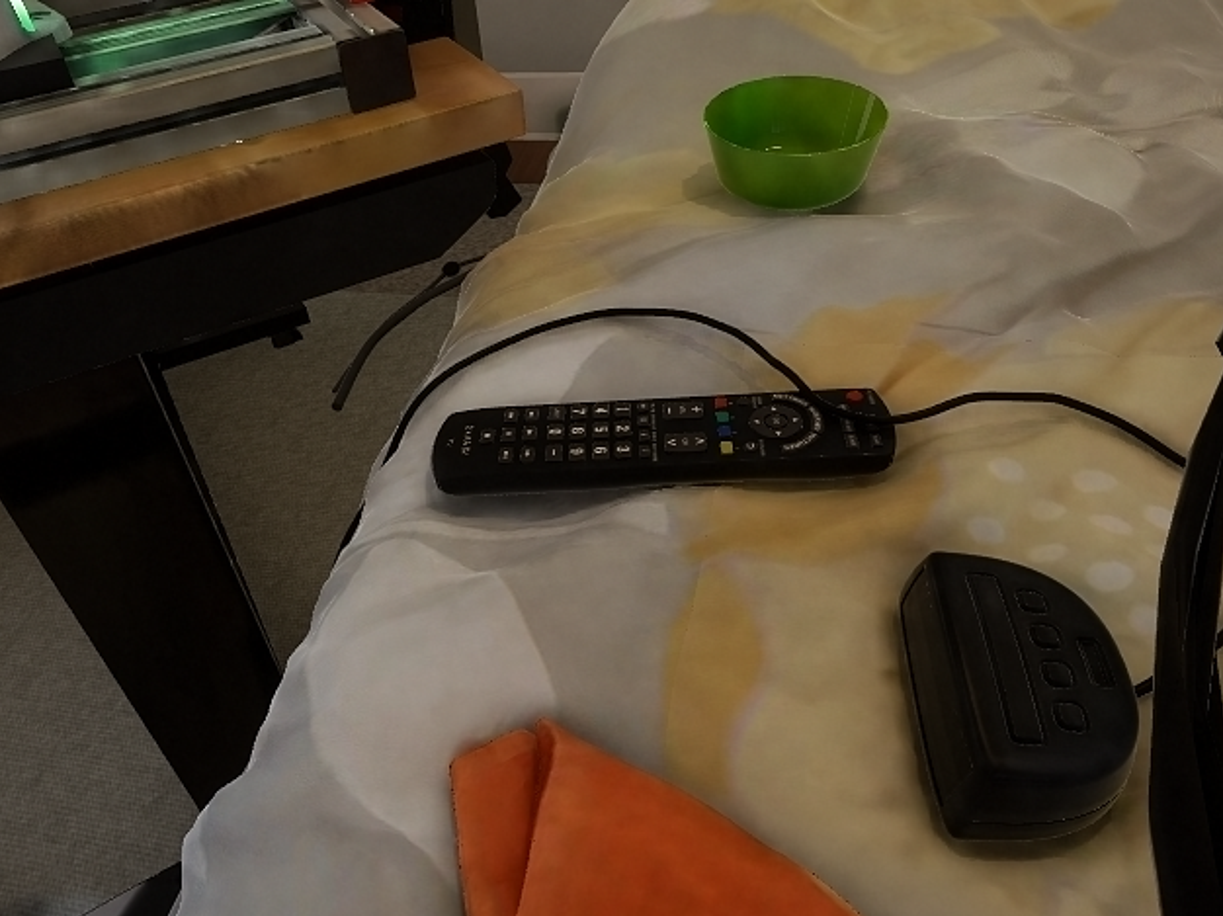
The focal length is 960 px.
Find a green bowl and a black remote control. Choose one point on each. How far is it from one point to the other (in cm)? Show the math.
Green bowl: pixel (794, 133), depth ≈ 69.0 cm
Black remote control: pixel (800, 448), depth ≈ 42.5 cm
Difference across the image ≈ 23.9 cm
Depth difference = 69.0 - 42.5 = 26.5 cm
Straight-line distance = sqrt(difference across the image^2 + depth difference^2) = sqrt(23.9^2 + 26.5^2) = 35.7 cm
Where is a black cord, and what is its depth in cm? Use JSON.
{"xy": [1036, 395], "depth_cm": 43.5}
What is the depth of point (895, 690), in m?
0.354
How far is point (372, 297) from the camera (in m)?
1.814
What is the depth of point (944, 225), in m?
0.571
